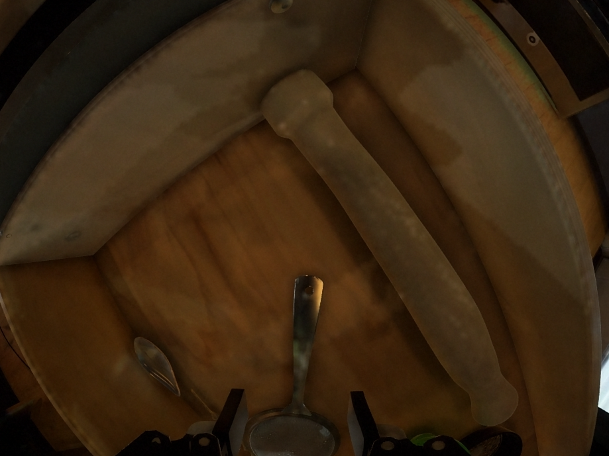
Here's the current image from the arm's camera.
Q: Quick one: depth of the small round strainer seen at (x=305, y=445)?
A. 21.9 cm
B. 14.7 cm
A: B
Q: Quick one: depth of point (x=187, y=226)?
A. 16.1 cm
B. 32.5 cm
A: A
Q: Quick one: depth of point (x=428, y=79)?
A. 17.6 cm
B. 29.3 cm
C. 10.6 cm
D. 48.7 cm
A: C
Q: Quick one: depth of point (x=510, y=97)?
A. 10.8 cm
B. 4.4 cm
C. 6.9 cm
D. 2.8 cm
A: C
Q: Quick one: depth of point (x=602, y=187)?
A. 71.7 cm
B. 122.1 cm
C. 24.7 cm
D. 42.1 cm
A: A
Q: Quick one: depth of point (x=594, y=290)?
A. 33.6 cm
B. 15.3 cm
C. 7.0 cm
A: C
